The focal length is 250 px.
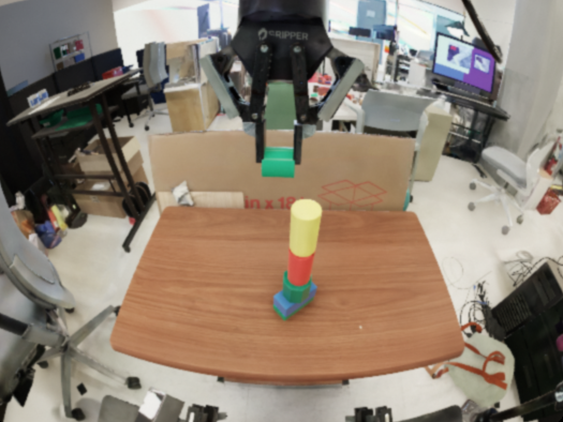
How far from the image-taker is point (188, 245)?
1.504 feet

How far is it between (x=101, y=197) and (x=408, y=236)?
5.893ft

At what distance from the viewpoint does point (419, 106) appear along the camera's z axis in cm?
126.8

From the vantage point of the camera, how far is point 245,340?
330 mm

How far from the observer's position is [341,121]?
5.700 feet

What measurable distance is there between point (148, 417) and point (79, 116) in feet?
5.063

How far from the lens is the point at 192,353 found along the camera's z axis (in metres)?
0.308

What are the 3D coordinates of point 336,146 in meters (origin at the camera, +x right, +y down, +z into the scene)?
(0.113, -0.132, 0.485)

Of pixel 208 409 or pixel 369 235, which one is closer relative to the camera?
pixel 208 409

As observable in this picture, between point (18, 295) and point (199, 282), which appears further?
point (18, 295)

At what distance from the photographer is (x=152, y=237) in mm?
470

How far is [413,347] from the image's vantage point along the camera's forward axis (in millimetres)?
307

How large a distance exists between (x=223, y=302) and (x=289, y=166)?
0.874 feet

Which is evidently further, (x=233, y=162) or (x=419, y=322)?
(x=233, y=162)

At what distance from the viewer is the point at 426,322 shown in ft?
1.096

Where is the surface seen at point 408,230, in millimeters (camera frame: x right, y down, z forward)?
(274, 45, 486)

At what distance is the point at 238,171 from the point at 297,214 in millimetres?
324

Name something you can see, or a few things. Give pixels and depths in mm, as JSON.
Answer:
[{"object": "yellow round rod", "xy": [307, 229], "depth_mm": 235}, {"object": "green half round block", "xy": [279, 159], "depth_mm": 216}, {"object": "black computer", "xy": [529, 287], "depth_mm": 726}, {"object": "light grey chair", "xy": [528, 177], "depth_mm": 1065}, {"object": "long flat strip", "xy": [163, 410], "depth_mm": 254}, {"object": "bag", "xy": [471, 373], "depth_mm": 705}]
